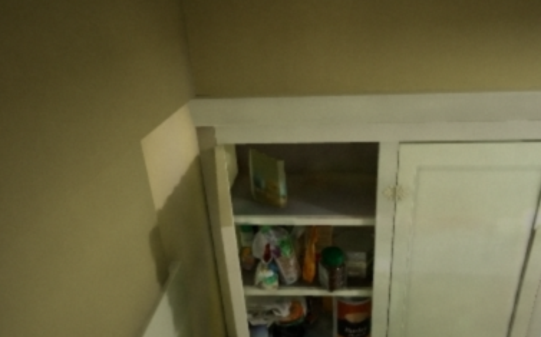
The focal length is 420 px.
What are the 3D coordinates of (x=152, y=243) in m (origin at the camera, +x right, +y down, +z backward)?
(-0.209, 0.134, -0.754)

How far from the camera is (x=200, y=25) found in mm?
938

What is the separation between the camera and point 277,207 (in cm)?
118.0

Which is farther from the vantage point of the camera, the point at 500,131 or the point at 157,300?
the point at 500,131

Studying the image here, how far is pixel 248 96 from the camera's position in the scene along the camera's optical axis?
0.958 m

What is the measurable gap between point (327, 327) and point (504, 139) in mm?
886

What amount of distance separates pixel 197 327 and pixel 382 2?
2.810ft

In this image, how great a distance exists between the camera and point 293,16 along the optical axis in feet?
2.961

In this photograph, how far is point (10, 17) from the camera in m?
0.442

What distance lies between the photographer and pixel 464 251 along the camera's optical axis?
1072 millimetres

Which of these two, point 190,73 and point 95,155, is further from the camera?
point 190,73

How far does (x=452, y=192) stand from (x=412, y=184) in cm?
10.5

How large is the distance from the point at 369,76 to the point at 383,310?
68.0 cm

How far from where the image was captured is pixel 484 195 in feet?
3.279

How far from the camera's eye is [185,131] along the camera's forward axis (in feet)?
3.156

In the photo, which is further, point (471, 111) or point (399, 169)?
point (399, 169)

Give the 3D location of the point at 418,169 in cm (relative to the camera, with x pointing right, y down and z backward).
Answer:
(36.4, 0.4, -99.8)

